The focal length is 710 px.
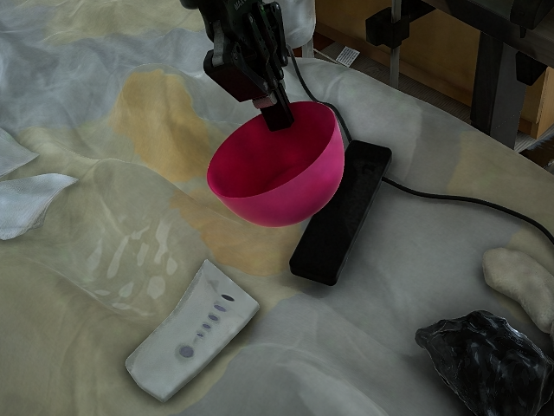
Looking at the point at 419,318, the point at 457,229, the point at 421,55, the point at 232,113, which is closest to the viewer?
the point at 419,318

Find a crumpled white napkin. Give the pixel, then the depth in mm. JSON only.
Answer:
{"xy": [27, 211], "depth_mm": 709}

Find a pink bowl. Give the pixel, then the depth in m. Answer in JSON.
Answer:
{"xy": [292, 164], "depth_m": 0.639}

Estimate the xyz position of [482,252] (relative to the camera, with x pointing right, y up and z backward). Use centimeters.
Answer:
(18.2, -3.9, -62.5)

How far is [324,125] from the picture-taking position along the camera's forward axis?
1.986 feet

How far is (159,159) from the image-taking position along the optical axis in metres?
0.786

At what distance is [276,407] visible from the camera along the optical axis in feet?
1.616

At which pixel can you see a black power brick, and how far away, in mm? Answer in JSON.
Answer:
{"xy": [349, 206], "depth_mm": 664}

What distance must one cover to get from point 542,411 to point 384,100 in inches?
14.37

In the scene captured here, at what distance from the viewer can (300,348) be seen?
0.549 meters

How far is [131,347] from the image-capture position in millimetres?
583

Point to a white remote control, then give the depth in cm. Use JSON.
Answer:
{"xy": [196, 314], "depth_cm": 59.4}

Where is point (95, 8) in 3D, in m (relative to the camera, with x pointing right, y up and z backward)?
(-0.245, 0.269, -0.953)

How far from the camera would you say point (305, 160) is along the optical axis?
0.634 metres

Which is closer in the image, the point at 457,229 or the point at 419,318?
the point at 419,318

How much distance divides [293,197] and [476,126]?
0.813 meters

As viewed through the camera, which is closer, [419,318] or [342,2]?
[419,318]

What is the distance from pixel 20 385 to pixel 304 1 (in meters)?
1.133

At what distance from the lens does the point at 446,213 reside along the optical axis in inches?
25.86

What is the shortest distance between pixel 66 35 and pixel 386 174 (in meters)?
0.482

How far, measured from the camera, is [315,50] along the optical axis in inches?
80.58
